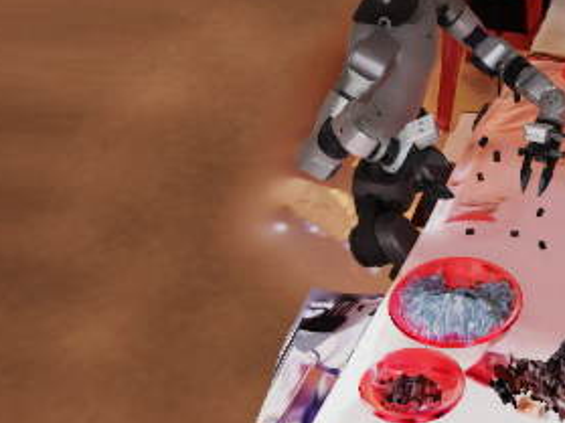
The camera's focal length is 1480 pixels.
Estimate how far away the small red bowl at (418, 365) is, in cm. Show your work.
Real size: about 17.2 cm
Edges: (358, 386), (465, 386)
Size in pixels = 465 - 358 = 107 px
Depth = focal length * real size / size in pixels = 1480 * 17.2 / 107 = 237.9 cm
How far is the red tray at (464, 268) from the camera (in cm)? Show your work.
Real size: about 23.3 cm
Edges: (386, 302), (522, 302)
Size in pixels = 522 - 386 = 136 px
Depth = focal length * real size / size in pixels = 1480 * 23.3 / 136 = 253.6 cm
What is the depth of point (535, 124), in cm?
271.9
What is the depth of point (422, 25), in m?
2.698
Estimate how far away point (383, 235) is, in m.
2.813
